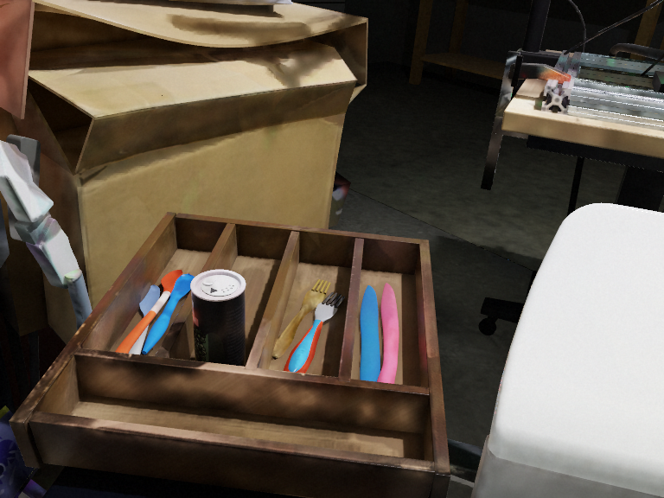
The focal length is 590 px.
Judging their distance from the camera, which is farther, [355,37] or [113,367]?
[355,37]

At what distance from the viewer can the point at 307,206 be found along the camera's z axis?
3.479 ft

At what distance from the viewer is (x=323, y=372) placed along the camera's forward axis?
1.661 feet

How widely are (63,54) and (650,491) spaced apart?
2.697ft

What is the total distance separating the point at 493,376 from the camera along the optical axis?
5.300ft

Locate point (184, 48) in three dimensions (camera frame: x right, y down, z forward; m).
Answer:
(-0.216, -0.293, 0.869)

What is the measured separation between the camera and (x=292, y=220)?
1.047 meters

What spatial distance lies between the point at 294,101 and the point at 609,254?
0.678 metres

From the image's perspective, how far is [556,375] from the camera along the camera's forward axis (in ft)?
0.871

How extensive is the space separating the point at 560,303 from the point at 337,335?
0.947ft

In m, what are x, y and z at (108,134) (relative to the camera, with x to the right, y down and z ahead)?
(-0.266, -0.136, 0.706)

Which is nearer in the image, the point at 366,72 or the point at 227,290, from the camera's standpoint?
the point at 227,290

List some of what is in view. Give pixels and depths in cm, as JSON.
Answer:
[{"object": "pink plastic knife", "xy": [390, 372], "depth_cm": 50.3}, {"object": "blue plastic knife", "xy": [371, 352], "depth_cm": 52.6}, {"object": "golden-yellow fork", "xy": [316, 296], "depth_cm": 59.7}, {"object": "dark grey cord", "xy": [635, 51], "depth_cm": 120.0}, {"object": "blue spoon", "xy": [156, 335], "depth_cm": 52.0}, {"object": "dark jar", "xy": [213, 329], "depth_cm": 45.2}]

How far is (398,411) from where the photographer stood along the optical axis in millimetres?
446

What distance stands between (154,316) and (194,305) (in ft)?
0.353

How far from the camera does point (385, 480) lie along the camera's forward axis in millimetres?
384

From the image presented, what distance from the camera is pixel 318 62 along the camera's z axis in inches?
37.29

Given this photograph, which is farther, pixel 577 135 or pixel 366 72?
pixel 366 72
